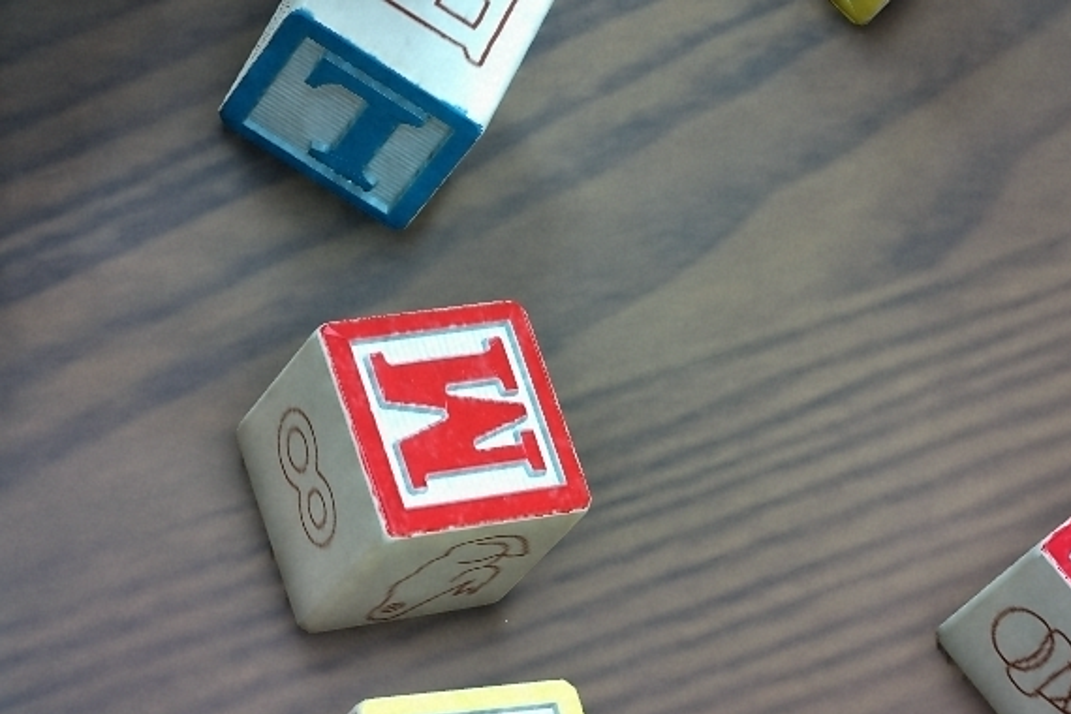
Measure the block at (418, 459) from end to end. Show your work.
Actual span ≈ 4.1 cm
Opposite edges: (261, 511), (561, 413)
Span in pixels = √((561 - 261)² + (511 - 413)²) = 316 px
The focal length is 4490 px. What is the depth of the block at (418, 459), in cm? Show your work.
Depth = focal length · actual span / span in pixels = 4490 · 4.1 / 316 = 58.3 cm
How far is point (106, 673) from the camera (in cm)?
55.8
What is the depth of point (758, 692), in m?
0.598
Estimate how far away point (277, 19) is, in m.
0.596
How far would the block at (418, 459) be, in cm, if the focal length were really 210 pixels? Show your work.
Depth = focal length · actual span / span in pixels = 210 · 4.1 / 316 = 2.7 cm
